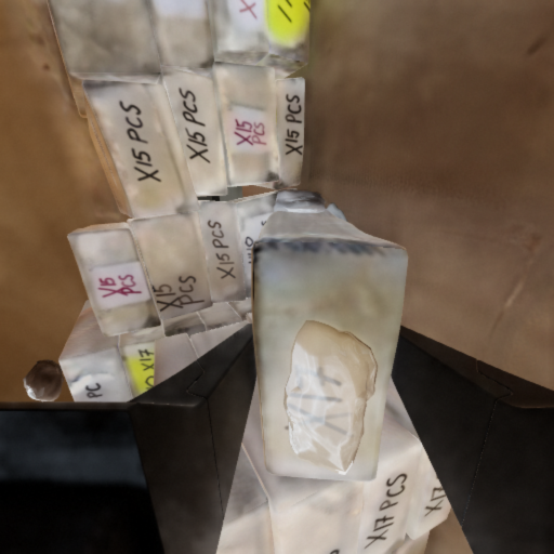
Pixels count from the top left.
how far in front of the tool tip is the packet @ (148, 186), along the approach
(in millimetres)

131

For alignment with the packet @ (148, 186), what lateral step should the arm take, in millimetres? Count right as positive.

-120

